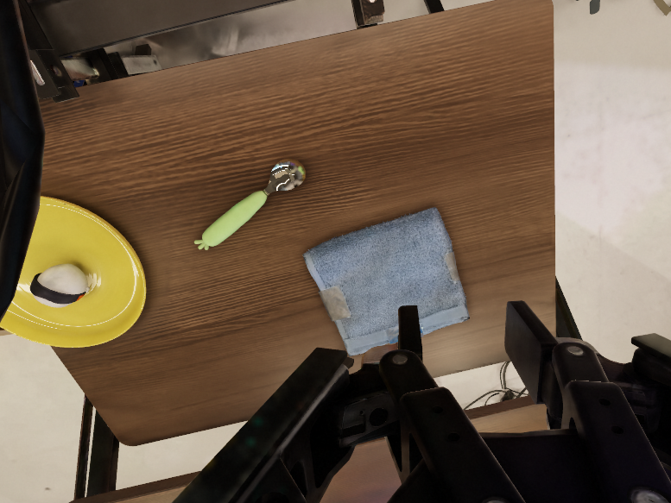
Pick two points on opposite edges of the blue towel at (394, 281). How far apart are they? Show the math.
Physical size ≈ 17.1 cm
Opposite edges: (323, 305), (455, 261)
Size in the image = √((455 - 323)² + (305 - 261)²) = 139 px
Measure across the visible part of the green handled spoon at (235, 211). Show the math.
Physical size ≈ 14.9 cm
Opposite edges: (194, 242), (302, 163)
Size in the image = √((302 - 194)² + (242 - 163)²) = 134 px
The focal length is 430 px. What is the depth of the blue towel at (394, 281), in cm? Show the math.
Distance = focal length · physical size / size in the image = 430 · 17.1 / 139 = 52.9 cm
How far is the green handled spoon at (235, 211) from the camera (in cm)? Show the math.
Distance = focal length · physical size / size in the image = 430 · 14.9 / 134 = 47.8 cm
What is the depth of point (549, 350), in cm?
13.4
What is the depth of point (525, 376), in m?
0.150
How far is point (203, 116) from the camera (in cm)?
42.5
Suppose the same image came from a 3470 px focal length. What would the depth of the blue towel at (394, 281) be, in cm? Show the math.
Distance = focal length · physical size / size in the image = 3470 · 17.1 / 139 = 426.9 cm
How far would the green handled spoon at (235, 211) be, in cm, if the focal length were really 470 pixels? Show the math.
Distance = focal length · physical size / size in the image = 470 · 14.9 / 134 = 52.3 cm
